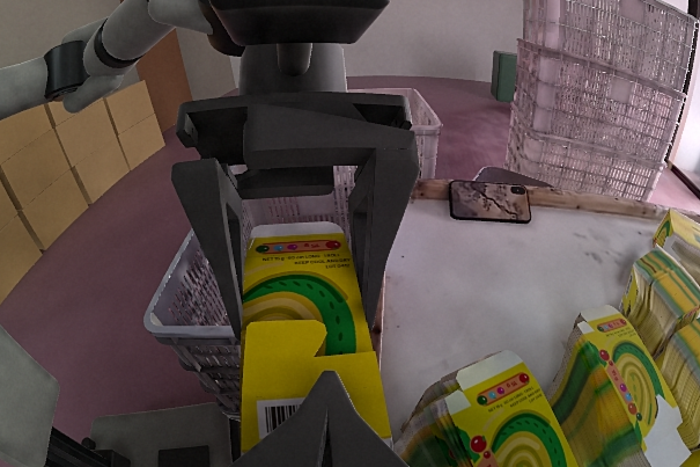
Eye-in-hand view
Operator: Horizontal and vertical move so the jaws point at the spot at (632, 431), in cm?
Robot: 21.8cm right and 8.6cm down
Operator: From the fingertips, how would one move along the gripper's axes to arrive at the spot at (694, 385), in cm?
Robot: 36.6cm right, 9.5cm down and 3.8cm forward
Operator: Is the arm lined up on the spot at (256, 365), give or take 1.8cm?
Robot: No
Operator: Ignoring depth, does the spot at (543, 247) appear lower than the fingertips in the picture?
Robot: No
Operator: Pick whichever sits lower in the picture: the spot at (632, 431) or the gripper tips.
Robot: The spot at (632, 431)
